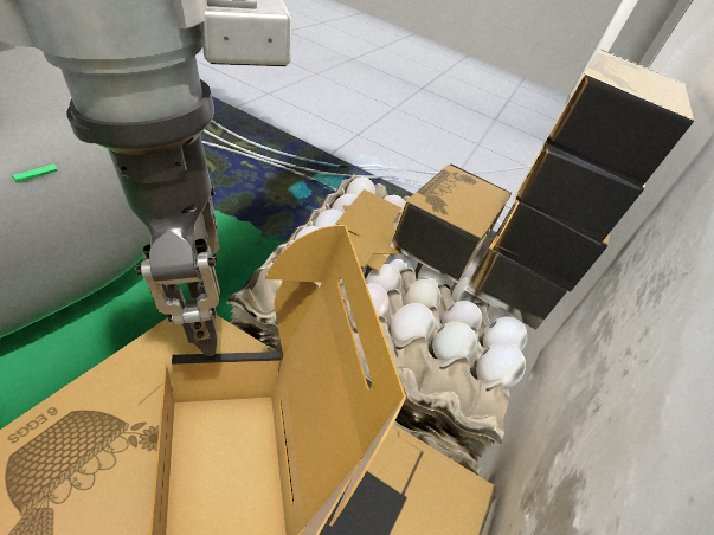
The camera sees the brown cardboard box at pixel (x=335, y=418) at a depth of 11.6 inches.
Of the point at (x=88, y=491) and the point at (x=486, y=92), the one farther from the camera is the point at (x=486, y=92).
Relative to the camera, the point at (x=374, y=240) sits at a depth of 21.4 inches.
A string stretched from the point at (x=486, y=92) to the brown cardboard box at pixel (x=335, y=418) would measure 77.2 inches.
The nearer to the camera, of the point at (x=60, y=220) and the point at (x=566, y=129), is the point at (x=566, y=129).
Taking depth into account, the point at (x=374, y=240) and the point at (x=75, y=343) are 16.6 inches apart.
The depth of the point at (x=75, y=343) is 24.1 inches.
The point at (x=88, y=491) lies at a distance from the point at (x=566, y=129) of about 19.0 inches.
